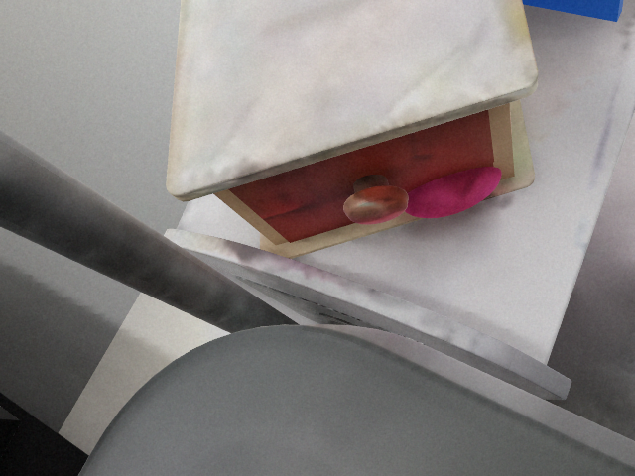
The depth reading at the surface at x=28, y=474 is 1163 millimetres.
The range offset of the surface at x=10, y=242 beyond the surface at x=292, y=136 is 1268 millimetres.
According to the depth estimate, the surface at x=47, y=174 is 171 millimetres from the camera.
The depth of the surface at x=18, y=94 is 1729 millimetres.
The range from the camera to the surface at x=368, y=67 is 259 millimetres.
